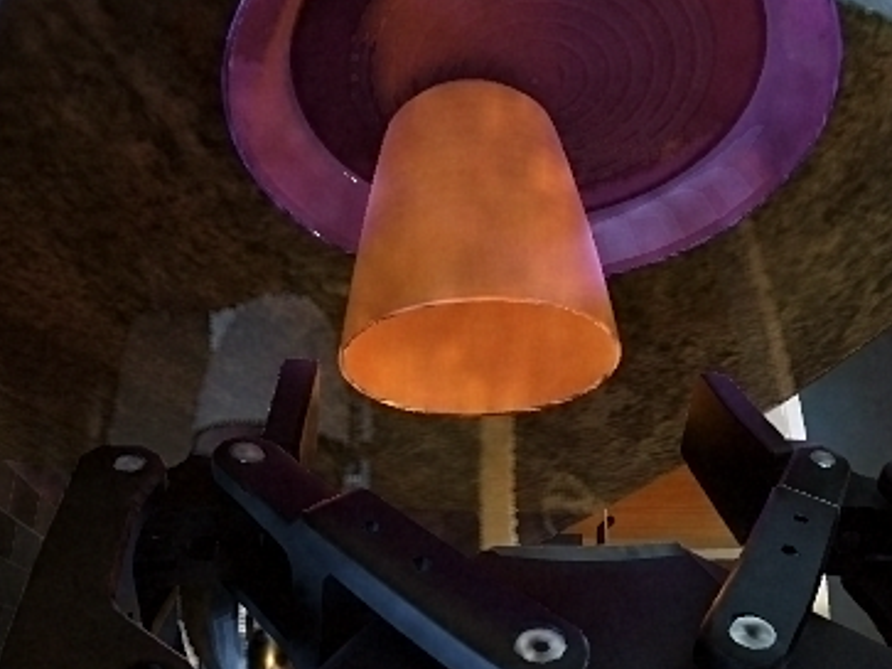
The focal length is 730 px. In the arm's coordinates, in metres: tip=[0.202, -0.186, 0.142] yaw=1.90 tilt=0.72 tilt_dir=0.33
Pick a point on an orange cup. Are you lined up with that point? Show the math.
Orange cup: pixel (490, 168)
Going straight down, the gripper lands at: (482, 94)
Offset right in the picture ≈ -0.003 m
Offset up in the picture ≈ 0.014 m, after correcting for the viewing angle (in raw pixels, the point is below the landing spot)
Picture right, in the arm's axes = (cos(yaw), sin(yaw)) = (cos(1.90), sin(1.90)) = (-0.323, 0.946)
Picture up, in the arm's axes = (-sin(yaw), cos(yaw)) = (-0.946, -0.323)
Move = offset right × picture right + offset up × picture up = -0.003 × (-0.323, 0.946) + 0.014 × (-0.946, -0.323) = (-0.012, -0.007) m
Goal = tip + move = (0.202, -0.186) + (-0.012, -0.007) = (0.190, -0.193) m
Distance to move = √((-0.012)² + (-0.007)²) = 0.014 m
Lined up (within 0.02 m)? 0.014 < 0.02, so yes
